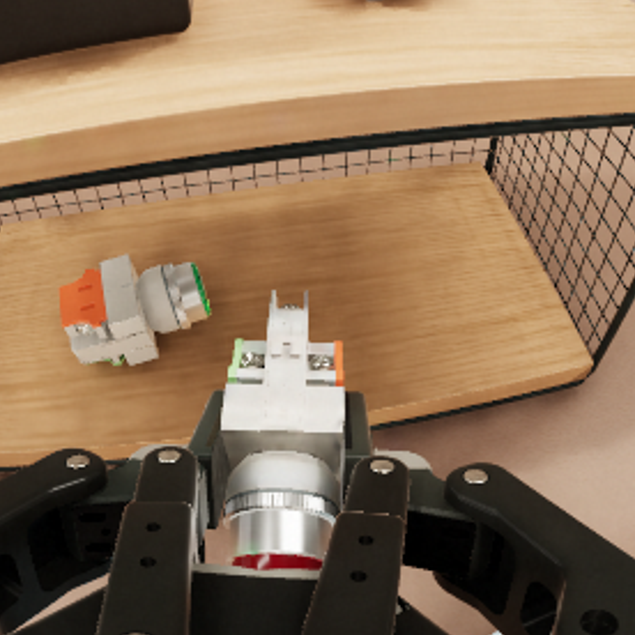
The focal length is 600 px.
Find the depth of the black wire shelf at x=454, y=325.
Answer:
266 millimeters
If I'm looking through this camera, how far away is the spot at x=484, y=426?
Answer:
253 millimeters
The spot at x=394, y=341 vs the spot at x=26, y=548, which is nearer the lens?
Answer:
the spot at x=26, y=548
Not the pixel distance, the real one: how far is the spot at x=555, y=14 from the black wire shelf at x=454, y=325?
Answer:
145 millimeters
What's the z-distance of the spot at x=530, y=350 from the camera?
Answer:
255 millimeters
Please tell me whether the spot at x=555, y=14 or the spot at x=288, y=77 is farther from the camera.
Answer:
the spot at x=555, y=14
